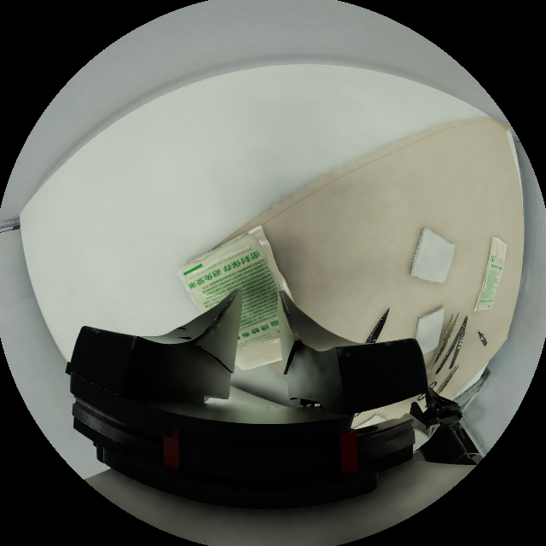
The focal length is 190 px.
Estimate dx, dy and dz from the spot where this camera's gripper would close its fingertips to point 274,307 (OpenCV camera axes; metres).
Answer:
(0.011, 0.020, 0.031)

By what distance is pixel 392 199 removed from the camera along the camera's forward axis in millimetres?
153

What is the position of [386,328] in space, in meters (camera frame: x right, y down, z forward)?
(0.135, 0.066, 0.195)

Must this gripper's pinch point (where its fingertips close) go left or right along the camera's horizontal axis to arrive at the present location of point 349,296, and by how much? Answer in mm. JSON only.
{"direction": "right", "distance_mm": 86}

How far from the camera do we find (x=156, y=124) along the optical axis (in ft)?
0.420

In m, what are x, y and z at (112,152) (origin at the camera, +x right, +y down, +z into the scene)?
(-0.179, -0.134, 0.131)

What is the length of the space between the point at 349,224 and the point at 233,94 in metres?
0.168

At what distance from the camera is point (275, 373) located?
212 mm

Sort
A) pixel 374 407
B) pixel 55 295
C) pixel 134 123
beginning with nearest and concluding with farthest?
pixel 374 407 → pixel 134 123 → pixel 55 295

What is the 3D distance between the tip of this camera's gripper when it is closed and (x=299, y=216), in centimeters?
7.1

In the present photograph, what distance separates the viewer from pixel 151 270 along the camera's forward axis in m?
0.172

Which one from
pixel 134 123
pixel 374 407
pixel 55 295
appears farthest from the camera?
pixel 55 295

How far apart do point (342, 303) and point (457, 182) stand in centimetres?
22.0

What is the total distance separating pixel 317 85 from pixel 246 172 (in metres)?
0.120

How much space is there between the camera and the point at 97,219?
152 millimetres

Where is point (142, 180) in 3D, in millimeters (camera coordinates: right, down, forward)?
(-128, -91, 145)

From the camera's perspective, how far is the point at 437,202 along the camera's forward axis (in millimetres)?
152

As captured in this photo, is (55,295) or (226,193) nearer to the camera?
(226,193)

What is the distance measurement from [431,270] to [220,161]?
24.8cm

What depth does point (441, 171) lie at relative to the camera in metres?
0.141

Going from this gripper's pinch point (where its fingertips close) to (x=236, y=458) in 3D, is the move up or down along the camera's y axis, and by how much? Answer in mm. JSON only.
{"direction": "down", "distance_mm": 18}

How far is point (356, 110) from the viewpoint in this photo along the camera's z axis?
0.423 ft

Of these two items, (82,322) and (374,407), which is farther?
(82,322)

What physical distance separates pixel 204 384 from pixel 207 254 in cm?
11.6

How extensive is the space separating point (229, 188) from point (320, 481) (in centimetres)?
17.8

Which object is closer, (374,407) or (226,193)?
(374,407)

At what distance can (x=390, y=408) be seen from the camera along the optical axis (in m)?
0.255
